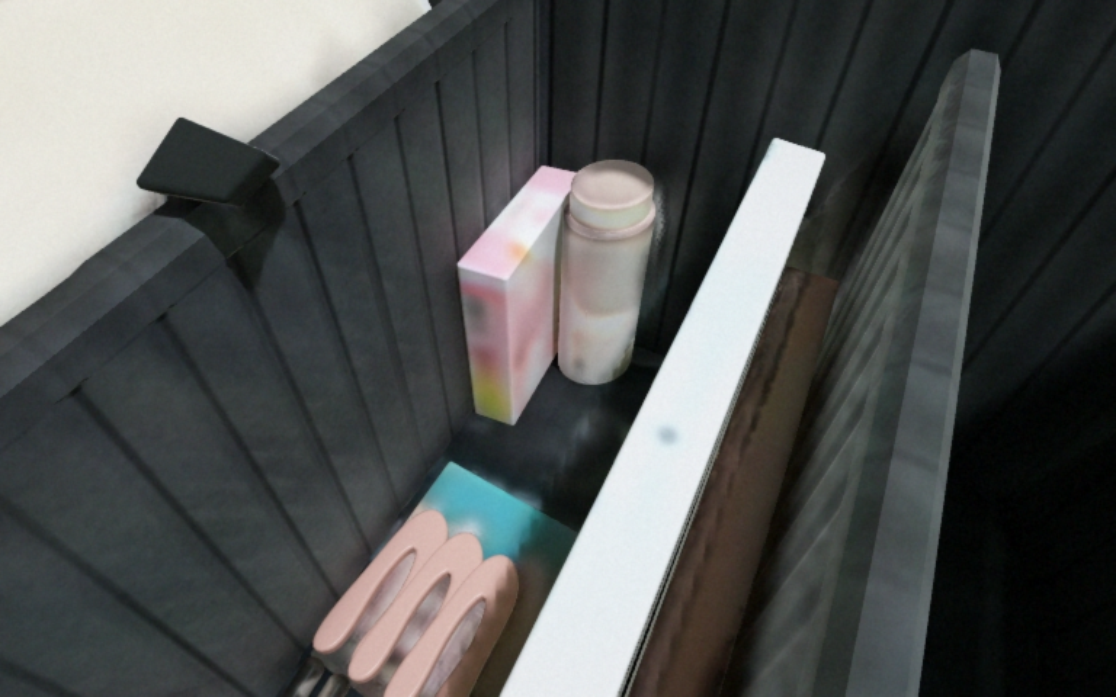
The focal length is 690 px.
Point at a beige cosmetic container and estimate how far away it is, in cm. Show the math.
Pixel: (611, 262)
Edge pixels: (561, 270), (645, 273)
Apparent size = sqrt((645 - 561)^2 + (273 - 270)^2) = 84 px
Physical size ≈ 2.6 cm
Depth = focal length * physical size / apparent size = 690 * 2.6 / 84 = 21.4 cm
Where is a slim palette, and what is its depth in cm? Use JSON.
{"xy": [615, 591], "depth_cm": 9.7}
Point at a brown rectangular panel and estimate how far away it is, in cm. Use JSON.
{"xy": [760, 410], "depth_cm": 13.9}
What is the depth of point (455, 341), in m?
0.21
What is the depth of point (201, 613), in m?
0.14
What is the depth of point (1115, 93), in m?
0.14
